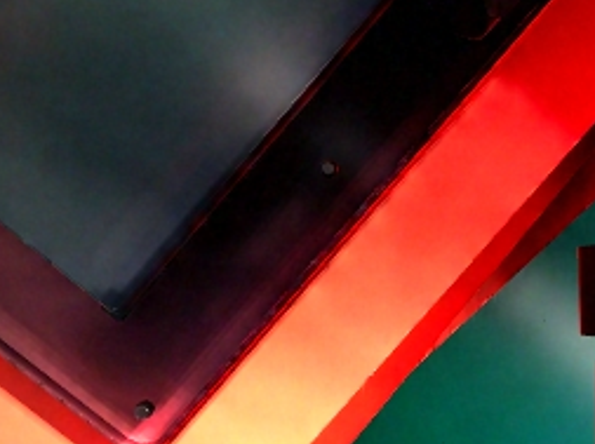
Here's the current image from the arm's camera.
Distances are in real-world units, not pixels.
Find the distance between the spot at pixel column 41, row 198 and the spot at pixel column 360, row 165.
7.4 cm
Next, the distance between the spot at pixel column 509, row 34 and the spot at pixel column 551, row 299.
16.6 cm
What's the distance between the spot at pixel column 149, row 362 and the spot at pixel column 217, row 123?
6.2 cm
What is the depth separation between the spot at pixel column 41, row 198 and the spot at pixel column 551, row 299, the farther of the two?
10.5 cm
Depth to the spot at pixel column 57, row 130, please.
14.1 cm
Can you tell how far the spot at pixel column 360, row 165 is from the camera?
13.4 cm
